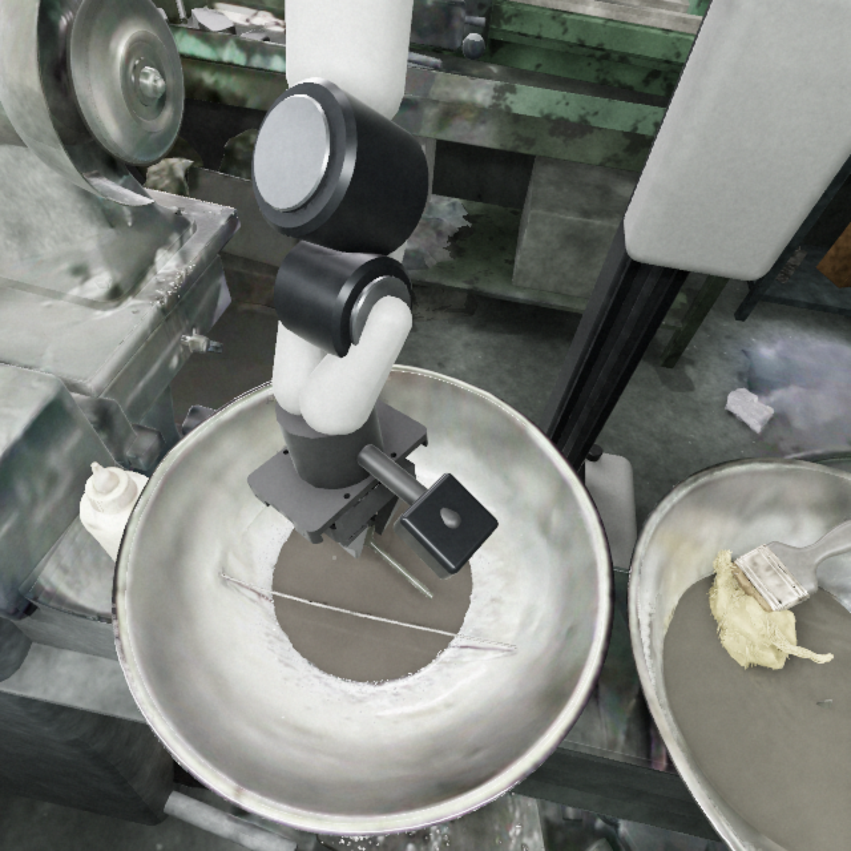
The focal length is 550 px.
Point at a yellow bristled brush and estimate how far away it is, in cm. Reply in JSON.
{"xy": [767, 636], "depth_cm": 40.1}
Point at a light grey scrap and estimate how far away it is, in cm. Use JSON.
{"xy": [747, 408], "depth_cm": 175.4}
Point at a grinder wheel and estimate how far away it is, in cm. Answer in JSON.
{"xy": [145, 64], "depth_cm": 44.5}
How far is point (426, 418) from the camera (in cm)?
46.7
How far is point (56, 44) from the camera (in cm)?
42.0
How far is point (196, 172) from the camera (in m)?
1.65
